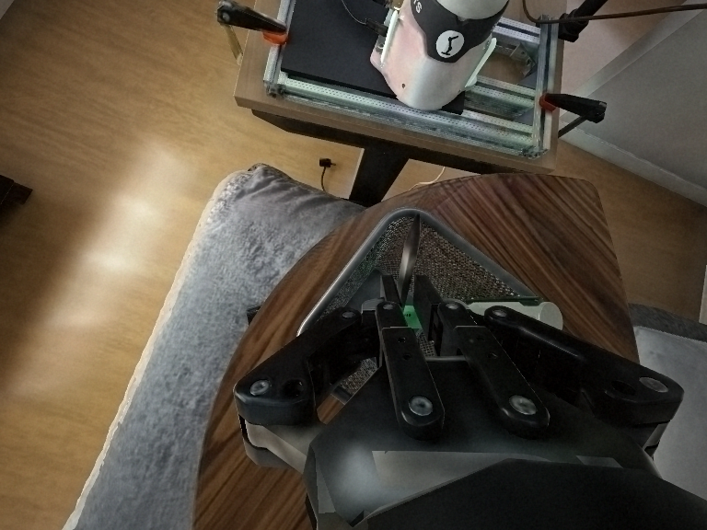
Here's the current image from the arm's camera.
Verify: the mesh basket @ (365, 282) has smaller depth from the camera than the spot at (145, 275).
yes
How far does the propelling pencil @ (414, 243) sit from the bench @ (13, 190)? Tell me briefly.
Just about 155.7 cm.
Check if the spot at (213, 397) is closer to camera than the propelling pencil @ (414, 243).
no
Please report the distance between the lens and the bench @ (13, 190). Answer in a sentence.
I'd estimate 101.0 cm.
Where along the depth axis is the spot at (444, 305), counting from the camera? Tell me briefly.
Roughly 12.6 cm.
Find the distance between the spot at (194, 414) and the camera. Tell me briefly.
Around 63.9 cm.
